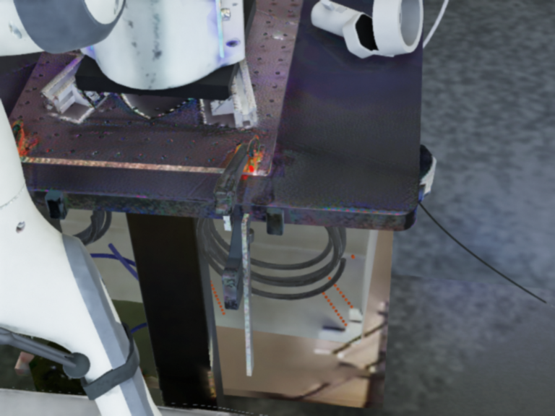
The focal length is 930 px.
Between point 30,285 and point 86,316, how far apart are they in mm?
49

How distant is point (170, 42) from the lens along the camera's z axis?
3.186 feet

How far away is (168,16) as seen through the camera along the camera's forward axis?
3.126ft

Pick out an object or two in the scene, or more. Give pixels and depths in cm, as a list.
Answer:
- white vr controller (385,42): 106.6 cm

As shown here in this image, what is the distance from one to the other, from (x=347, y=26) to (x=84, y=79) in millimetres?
307

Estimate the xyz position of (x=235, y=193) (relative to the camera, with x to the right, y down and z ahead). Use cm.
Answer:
(-4.1, -1.4, 89.9)

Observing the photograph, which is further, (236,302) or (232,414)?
(232,414)

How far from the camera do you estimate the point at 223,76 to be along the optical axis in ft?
3.313

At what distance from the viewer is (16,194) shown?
1.946 feet

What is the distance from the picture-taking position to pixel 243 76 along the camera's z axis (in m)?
1.029

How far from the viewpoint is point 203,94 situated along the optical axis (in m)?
1.011

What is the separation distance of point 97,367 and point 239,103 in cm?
41.8

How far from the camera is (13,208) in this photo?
23.21 inches

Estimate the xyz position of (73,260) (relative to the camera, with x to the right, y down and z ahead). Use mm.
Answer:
(-137, 35, 626)

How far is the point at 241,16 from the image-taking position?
107.7cm

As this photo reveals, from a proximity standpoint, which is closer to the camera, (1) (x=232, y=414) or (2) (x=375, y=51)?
(2) (x=375, y=51)

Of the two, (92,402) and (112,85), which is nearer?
(112,85)

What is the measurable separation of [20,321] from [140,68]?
43.7 centimetres
